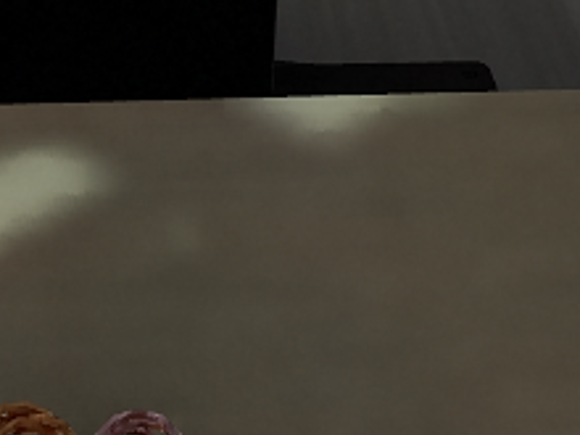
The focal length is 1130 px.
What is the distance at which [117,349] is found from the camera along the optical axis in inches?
5.85

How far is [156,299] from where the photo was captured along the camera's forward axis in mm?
156

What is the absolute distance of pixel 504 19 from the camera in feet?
5.161

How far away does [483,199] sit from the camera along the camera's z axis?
0.175 metres

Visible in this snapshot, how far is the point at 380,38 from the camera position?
1526mm

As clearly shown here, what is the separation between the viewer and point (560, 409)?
145 mm

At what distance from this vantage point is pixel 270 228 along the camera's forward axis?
6.59 inches

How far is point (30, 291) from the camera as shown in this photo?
15.5 centimetres

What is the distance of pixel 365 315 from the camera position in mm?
156
